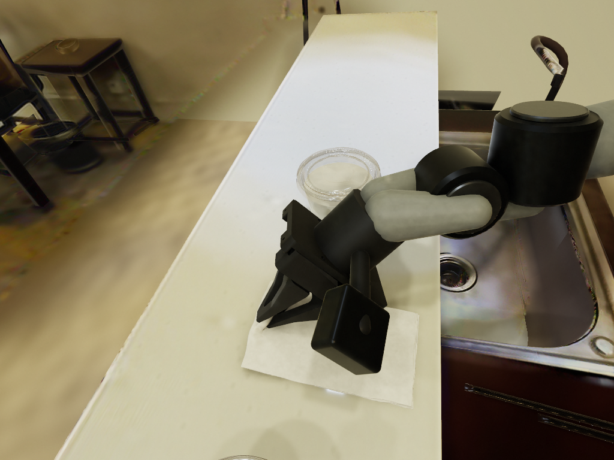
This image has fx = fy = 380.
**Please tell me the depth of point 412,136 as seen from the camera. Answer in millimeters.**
558

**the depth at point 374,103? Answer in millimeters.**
638

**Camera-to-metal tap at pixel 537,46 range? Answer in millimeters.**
694

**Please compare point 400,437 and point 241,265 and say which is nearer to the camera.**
point 400,437

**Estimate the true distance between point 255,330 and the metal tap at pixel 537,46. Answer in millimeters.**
731

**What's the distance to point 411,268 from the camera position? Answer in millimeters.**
393

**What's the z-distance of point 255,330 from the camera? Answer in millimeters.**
340

